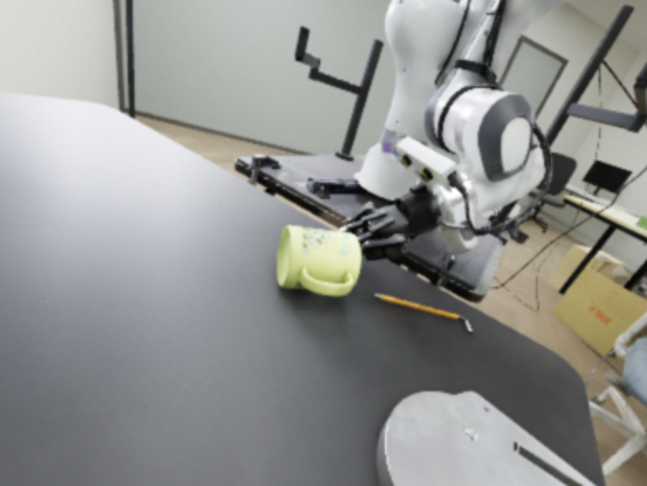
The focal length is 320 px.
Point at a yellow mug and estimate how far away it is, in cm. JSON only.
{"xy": [339, 266], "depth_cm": 41.5}
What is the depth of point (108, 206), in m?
0.47
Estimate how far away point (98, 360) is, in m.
0.27
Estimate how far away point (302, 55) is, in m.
0.74
